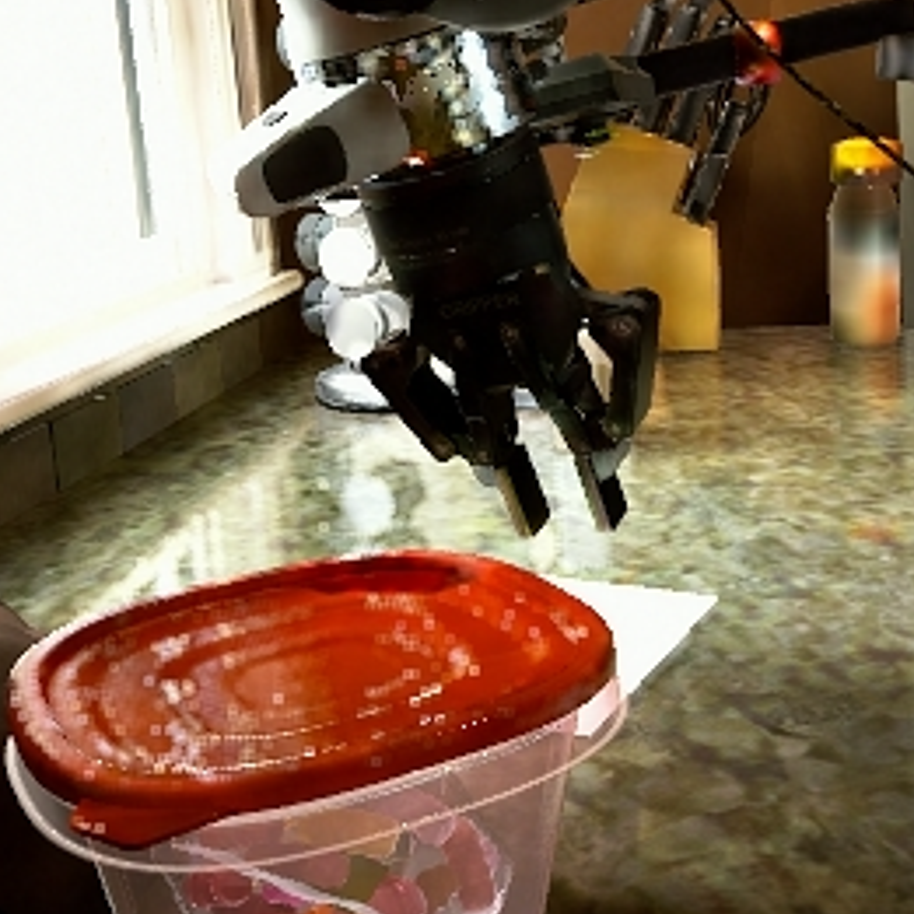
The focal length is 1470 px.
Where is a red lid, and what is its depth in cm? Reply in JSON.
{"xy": [348, 635], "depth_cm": 45.6}
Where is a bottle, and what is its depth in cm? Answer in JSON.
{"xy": [859, 313], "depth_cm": 131.0}
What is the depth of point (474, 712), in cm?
37.0
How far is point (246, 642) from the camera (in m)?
0.453
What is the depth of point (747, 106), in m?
1.357
